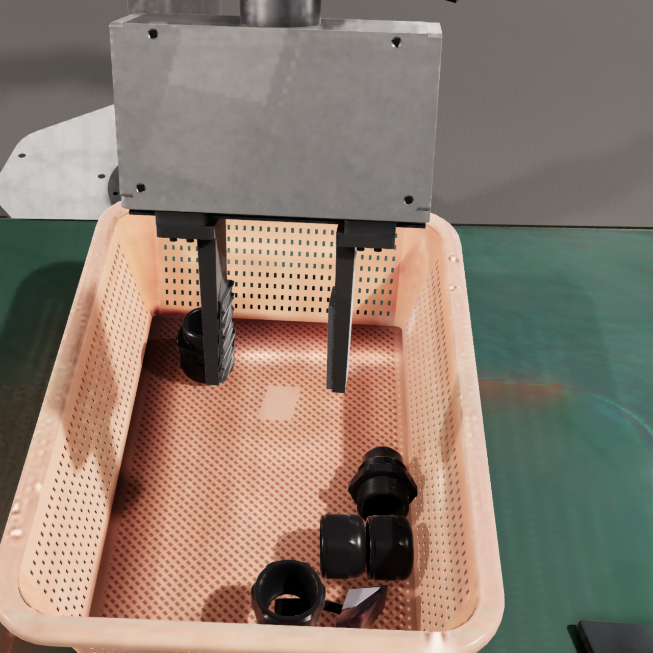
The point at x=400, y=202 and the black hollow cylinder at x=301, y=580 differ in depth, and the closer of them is the point at x=400, y=202.
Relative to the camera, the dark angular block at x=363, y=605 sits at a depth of 56 cm.
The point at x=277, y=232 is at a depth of 72 cm.
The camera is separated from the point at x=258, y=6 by 41 cm.
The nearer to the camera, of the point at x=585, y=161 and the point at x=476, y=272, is the point at x=476, y=272.
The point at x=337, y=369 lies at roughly 48 cm from the camera.
